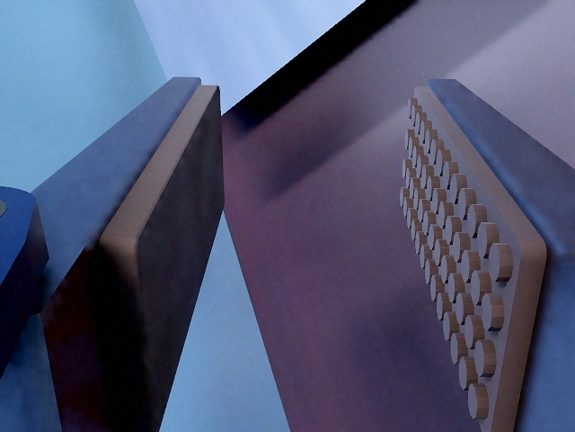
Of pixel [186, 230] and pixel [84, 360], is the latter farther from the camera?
nope
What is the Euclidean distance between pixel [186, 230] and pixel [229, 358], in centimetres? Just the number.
15.6
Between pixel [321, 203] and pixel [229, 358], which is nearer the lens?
pixel [321, 203]
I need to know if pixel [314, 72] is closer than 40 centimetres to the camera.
yep
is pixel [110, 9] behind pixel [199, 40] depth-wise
yep
